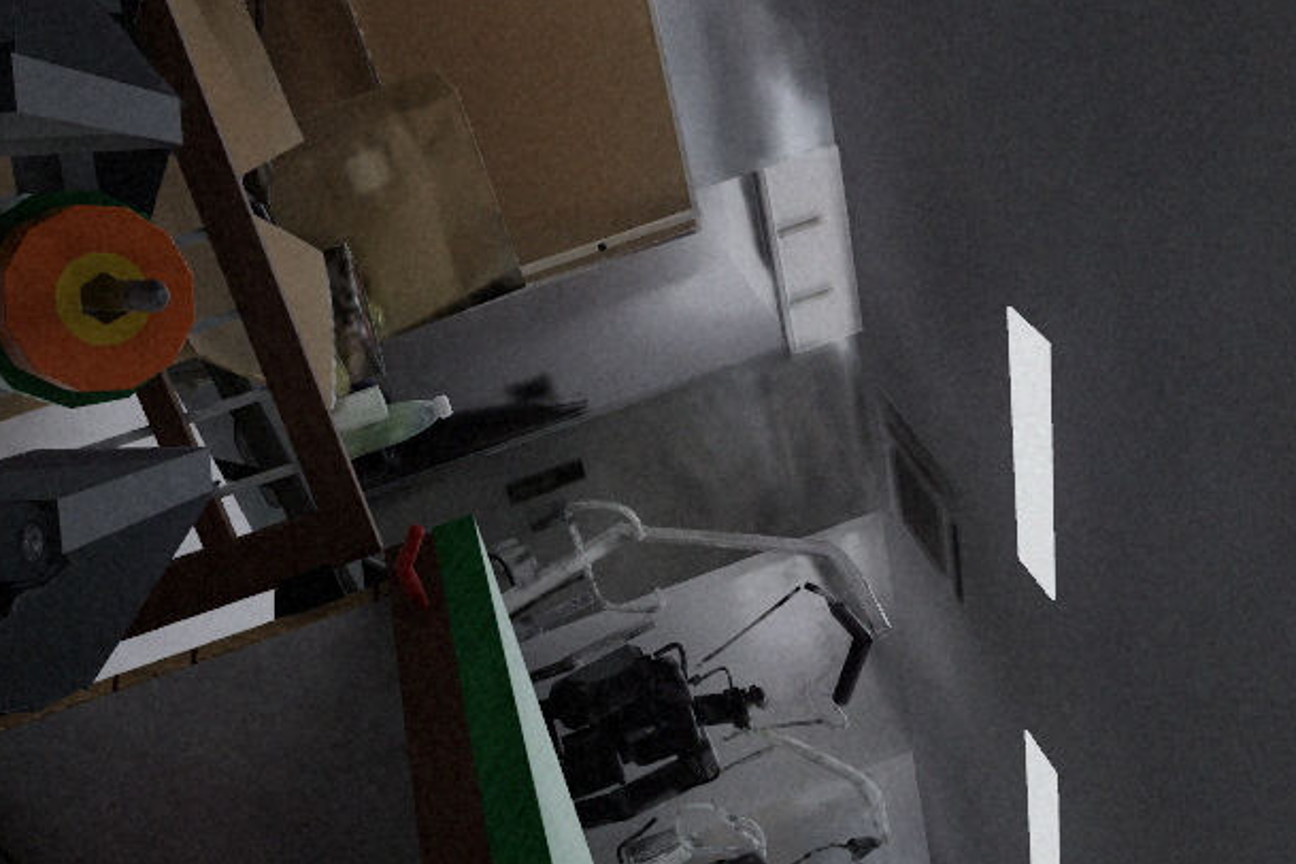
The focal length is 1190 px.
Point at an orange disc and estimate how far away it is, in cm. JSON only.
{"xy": [67, 241], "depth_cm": 18.9}
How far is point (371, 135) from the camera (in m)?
1.849
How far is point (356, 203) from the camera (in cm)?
190.5
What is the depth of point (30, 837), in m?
0.342
